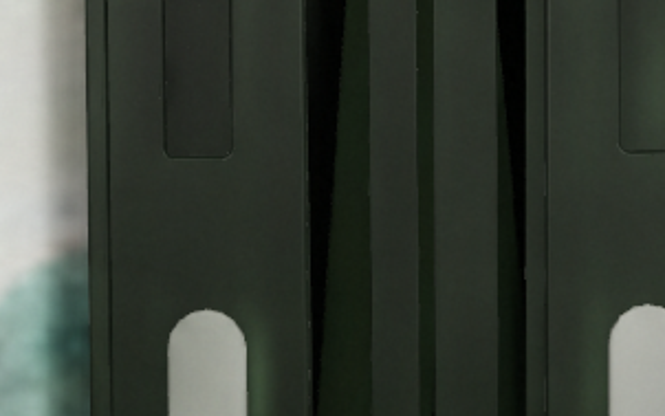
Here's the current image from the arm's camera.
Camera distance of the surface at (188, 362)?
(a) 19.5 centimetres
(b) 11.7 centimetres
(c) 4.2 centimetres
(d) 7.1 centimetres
b
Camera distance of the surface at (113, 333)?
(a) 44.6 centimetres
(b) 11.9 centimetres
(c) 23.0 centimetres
b
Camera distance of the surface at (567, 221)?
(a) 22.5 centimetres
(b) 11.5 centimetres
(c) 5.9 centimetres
b
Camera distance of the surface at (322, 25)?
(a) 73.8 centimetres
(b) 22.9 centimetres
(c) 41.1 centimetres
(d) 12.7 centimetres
d
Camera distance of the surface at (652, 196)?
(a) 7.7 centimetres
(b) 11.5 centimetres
b
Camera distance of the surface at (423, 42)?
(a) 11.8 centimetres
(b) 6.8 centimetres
a
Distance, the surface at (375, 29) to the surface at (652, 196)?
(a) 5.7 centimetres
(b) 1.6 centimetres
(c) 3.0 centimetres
c
